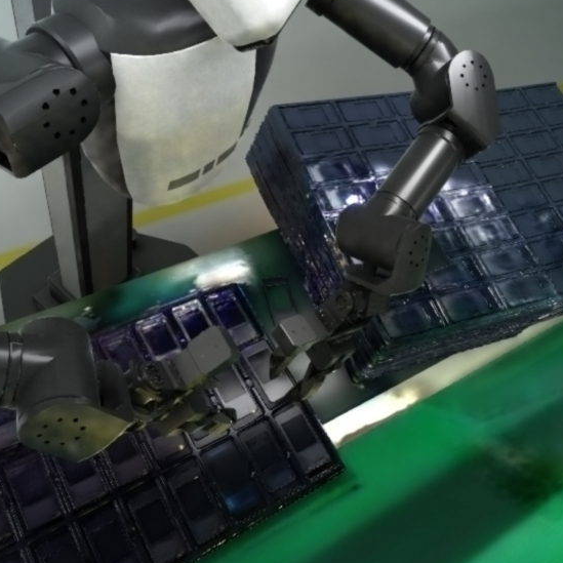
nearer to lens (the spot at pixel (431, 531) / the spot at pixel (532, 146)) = the spot at pixel (431, 531)
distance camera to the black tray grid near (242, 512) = 96.8 centimetres
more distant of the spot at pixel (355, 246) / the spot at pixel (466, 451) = the spot at pixel (466, 451)
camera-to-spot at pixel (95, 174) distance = 115.2 centimetres
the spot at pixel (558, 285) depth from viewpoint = 122.1 centimetres
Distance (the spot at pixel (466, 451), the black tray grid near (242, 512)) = 43.0 centimetres
